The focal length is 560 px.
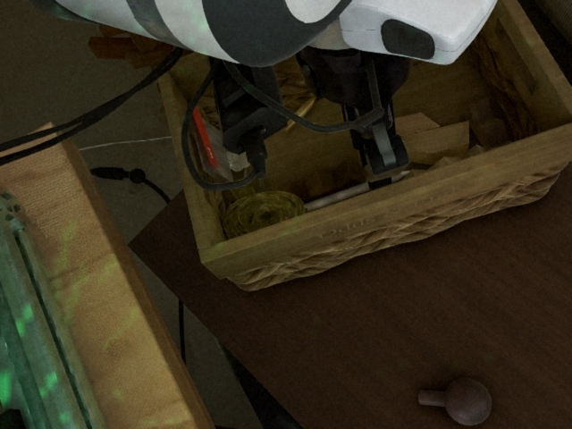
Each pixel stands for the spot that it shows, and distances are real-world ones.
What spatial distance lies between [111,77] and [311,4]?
1.311 meters

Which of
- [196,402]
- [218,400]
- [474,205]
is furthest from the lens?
[218,400]

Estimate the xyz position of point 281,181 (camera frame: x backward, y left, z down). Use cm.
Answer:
(-55.8, 0.4, -3.2)

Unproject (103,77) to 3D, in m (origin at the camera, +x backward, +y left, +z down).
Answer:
(-1.437, 0.468, -0.351)

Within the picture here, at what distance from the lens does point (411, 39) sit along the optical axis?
1.014ft

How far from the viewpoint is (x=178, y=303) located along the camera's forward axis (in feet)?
3.841

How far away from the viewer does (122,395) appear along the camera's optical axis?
36.0 centimetres

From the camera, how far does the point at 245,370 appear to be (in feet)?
3.233

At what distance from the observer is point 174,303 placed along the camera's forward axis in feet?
3.846

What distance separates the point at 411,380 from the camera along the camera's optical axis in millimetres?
476

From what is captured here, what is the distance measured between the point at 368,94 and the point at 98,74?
122.8 centimetres

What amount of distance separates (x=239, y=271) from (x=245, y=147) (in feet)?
0.506

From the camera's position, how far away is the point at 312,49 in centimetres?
35.9

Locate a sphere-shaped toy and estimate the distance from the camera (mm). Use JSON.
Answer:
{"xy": [465, 396], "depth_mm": 431}

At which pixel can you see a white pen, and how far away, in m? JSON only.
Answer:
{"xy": [346, 192], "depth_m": 0.531}

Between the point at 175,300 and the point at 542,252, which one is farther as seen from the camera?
the point at 175,300

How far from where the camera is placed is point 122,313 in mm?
382

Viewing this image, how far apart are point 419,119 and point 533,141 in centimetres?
14.1

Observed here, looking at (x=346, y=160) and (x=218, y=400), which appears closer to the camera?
(x=346, y=160)
